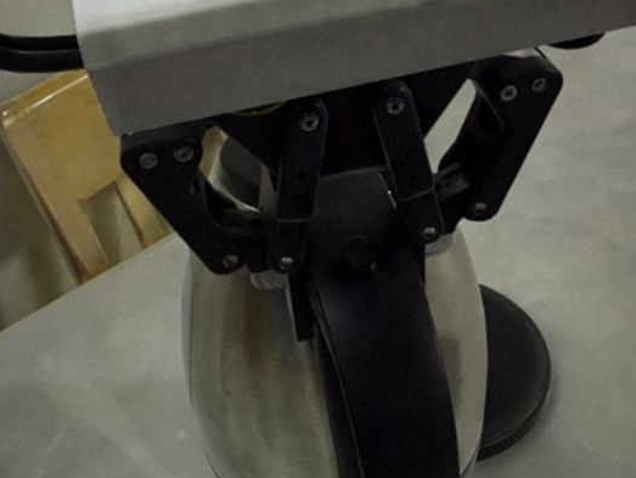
Prompt: From where this photo was taken, how far away is the surface at (439, 123)?
A) 120 millimetres
B) 785 millimetres
C) 225 millimetres
D) 420 millimetres
Response: B) 785 millimetres

Prompt: Out of the surface at (134, 442) and the surface at (426, 237), which is closer in?
A) the surface at (134, 442)
B) the surface at (426, 237)
Response: B) the surface at (426, 237)

Prompt: Tell me the distance from the camera to the surface at (381, 99).
A) 92 millimetres
B) 216 millimetres
C) 141 millimetres
Response: B) 216 millimetres

Prompt: Would you say the surface at (107, 293) sits under 1000 millimetres away from the camera?
A) Yes
B) No
Response: A) Yes

Prompt: How far is the surface at (134, 442) from the surface at (439, 123)?
A) 880 millimetres
B) 3358 millimetres
C) 451 millimetres
D) 1719 millimetres
Response: C) 451 millimetres

Prompt: What's the depth to the surface at (513, 101)?
A) 116 millimetres
B) 232 millimetres
Response: B) 232 millimetres

